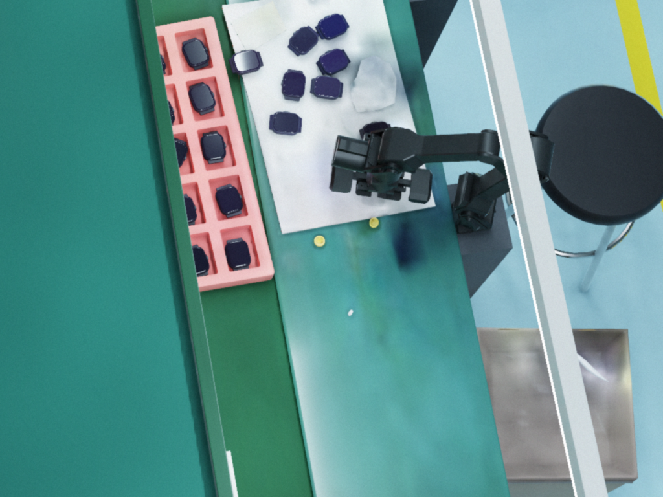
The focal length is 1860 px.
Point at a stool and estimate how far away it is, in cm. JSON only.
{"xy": [590, 148], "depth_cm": 390.3}
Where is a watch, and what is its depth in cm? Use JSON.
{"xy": [243, 63], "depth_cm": 352.7}
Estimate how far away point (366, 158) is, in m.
3.286
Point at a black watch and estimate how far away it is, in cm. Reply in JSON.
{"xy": [208, 140], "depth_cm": 347.8}
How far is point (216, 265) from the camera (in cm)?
340.6
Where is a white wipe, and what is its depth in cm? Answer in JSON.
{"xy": [381, 87], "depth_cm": 355.7}
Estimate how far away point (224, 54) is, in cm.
356.1
